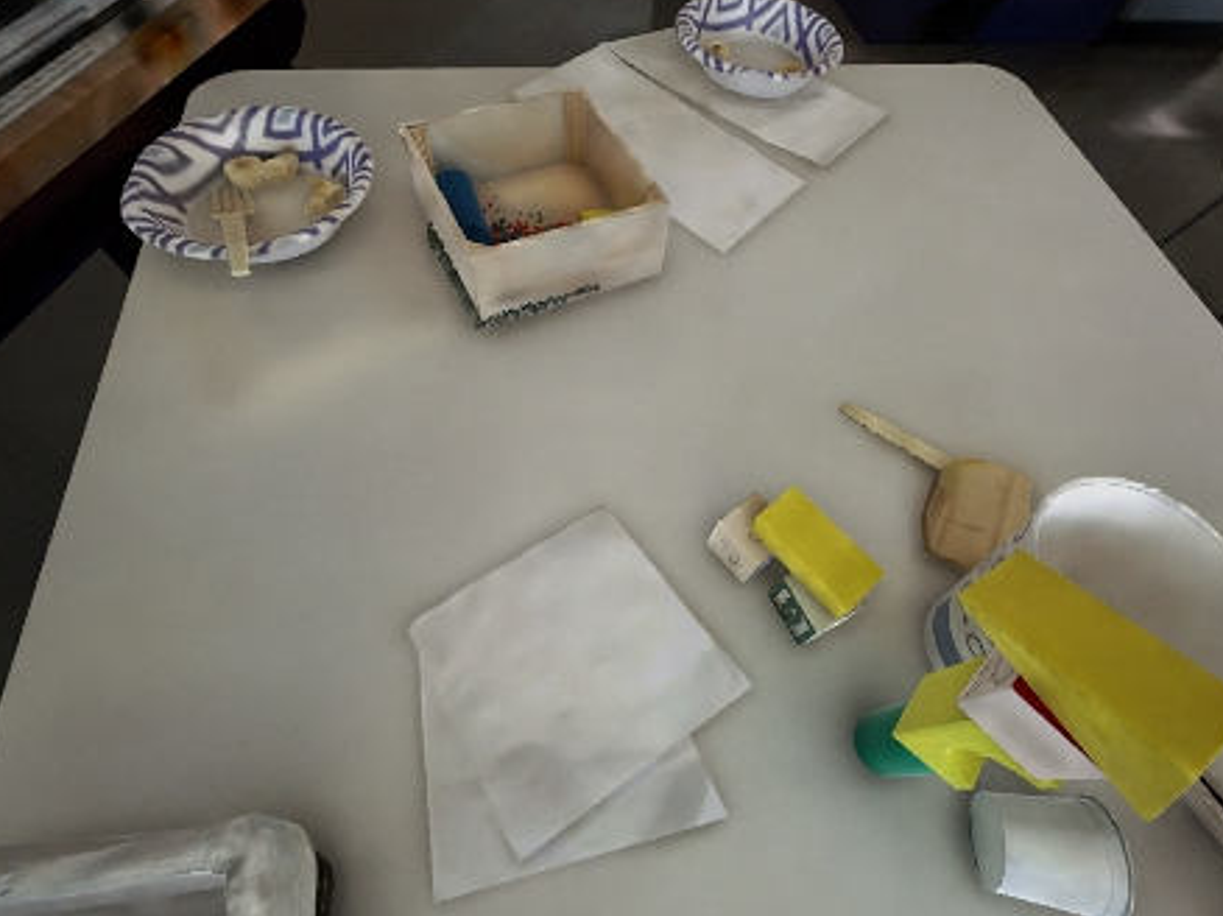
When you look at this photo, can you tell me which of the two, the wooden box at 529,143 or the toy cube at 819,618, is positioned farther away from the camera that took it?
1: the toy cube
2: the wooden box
2: the wooden box
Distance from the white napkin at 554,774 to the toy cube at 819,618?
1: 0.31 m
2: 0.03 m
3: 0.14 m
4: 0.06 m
3: 0.14 m
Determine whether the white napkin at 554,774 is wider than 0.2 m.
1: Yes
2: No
2: No
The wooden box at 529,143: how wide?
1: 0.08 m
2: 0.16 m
2: 0.16 m
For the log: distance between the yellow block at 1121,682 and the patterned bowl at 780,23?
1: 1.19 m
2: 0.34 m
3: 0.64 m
3: 0.64 m
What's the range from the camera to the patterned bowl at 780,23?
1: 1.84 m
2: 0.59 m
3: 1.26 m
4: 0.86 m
2: 0.59 m
